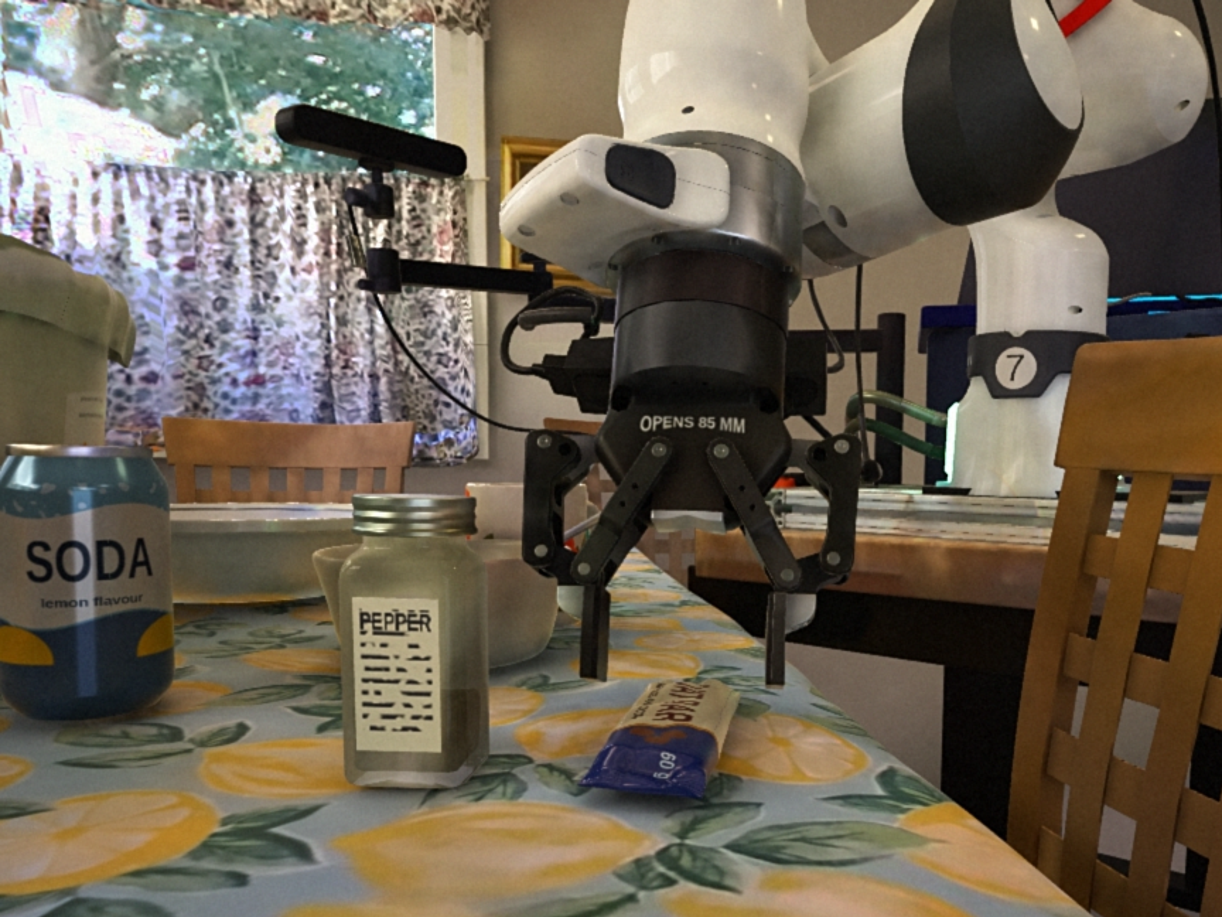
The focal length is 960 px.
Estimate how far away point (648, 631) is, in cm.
64.4
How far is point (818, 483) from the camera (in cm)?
40.4
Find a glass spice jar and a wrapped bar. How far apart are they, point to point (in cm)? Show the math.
Glass spice jar: pixel (412, 617), depth ≈ 32.5 cm
Wrapped bar: pixel (672, 763), depth ≈ 33.2 cm
Difference across the image ≈ 10.1 cm
Depth difference = 33.2 − 32.5 = 0.7 cm
Total distance = √(difference across the image² + depth difference²) = √(10.1² + 0.7²) = 10.1 cm
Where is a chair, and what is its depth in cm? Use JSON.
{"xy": [304, 439], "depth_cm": 178.7}
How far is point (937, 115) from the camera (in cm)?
41.0
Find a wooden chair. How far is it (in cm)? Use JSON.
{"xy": [1201, 411], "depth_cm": 57.1}
